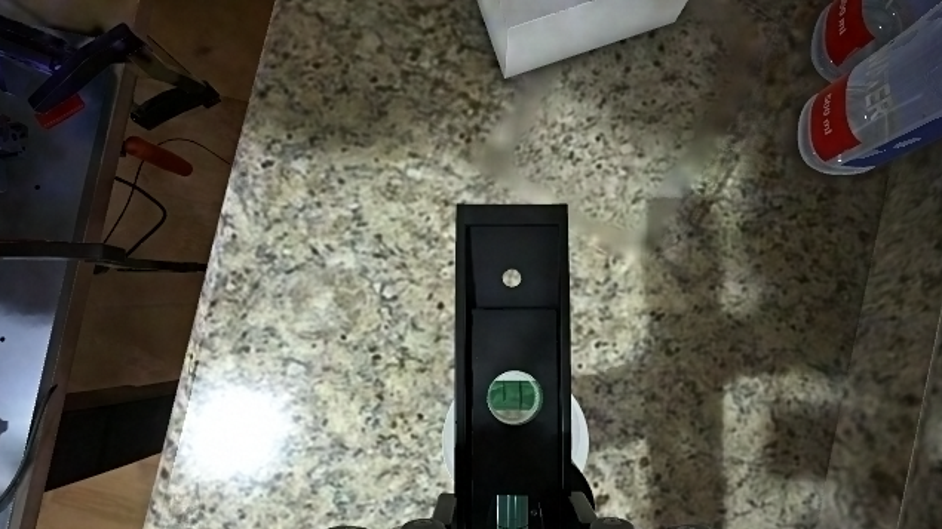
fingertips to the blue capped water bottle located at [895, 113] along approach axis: 11.0 cm
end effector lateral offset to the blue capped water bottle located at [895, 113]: right by 22.3 cm
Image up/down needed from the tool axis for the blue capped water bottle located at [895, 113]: up
